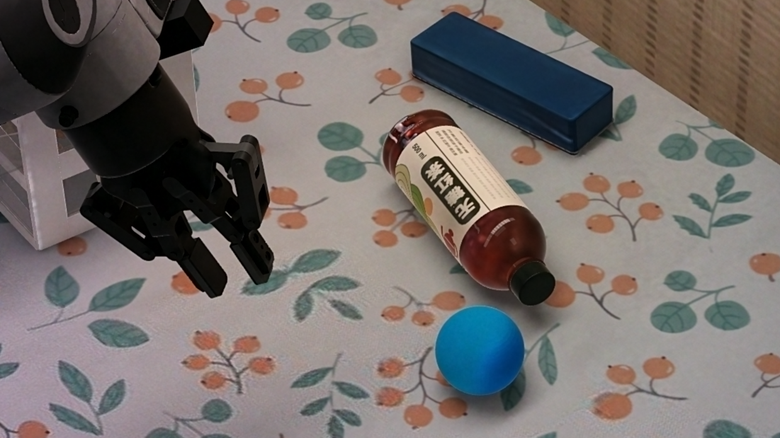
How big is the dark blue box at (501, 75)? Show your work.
Physical size ~ 17.3 cm
Edges: (418, 34), (607, 127)
Size in pixels = sqrt((607 - 418)**2 + (127 - 34)**2) = 211 px
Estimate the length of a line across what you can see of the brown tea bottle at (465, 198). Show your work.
Physical size ~ 6.4 cm
Edges: (431, 227), (497, 172)
Size in pixels = sqrt((497 - 431)**2 + (227 - 172)**2) = 86 px
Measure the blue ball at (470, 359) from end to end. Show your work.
Physical size ~ 6.3 cm
Edges: (448, 382), (511, 319)
Size in pixels = sqrt((511 - 448)**2 + (382 - 319)**2) = 89 px
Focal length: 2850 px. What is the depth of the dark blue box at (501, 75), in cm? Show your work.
Distance from the camera = focal length * physical size / size in pixels = 2850 * 17.3 / 211 = 233.7 cm
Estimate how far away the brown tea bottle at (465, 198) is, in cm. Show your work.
Distance from the camera = focal length * physical size / size in pixels = 2850 * 6.4 / 86 = 212.1 cm
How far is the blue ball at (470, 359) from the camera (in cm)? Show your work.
Distance from the camera = focal length * physical size / size in pixels = 2850 * 6.3 / 89 = 201.7 cm
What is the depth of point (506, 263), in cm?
206.9
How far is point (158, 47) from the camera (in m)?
1.786
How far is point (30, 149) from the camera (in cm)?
209.1
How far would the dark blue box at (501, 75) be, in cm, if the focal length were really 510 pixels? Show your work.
Distance from the camera = focal length * physical size / size in pixels = 510 * 17.3 / 211 = 41.8 cm
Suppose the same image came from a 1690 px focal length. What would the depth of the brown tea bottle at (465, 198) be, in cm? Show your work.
Distance from the camera = focal length * physical size / size in pixels = 1690 * 6.4 / 86 = 125.8 cm
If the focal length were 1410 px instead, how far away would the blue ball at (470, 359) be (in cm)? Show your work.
Distance from the camera = focal length * physical size / size in pixels = 1410 * 6.3 / 89 = 99.8 cm
